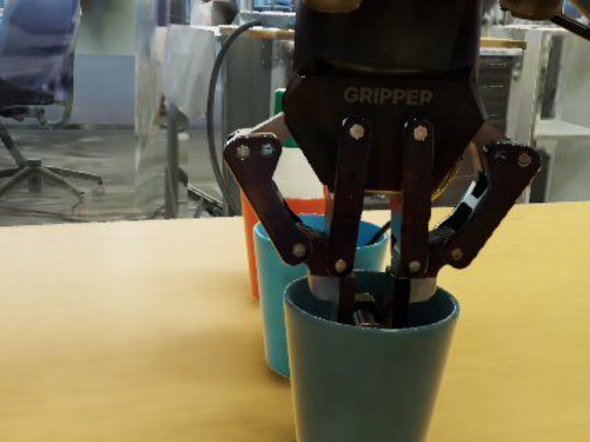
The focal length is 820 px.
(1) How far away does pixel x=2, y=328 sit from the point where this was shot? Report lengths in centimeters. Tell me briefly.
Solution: Depth: 52 centimetres.
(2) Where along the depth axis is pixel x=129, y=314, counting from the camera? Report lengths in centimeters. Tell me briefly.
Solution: 56 centimetres, roughly.
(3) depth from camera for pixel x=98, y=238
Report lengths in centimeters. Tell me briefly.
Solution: It's roughly 73 centimetres from the lens.
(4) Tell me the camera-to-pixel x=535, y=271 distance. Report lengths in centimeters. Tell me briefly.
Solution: Roughly 70 centimetres from the viewpoint.
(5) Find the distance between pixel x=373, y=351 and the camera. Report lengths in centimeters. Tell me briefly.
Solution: Looks like 33 centimetres.
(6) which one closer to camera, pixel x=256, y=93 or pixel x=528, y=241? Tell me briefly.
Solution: It's pixel x=528, y=241.
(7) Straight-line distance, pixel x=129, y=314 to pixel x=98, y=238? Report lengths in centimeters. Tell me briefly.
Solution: approx 19 centimetres
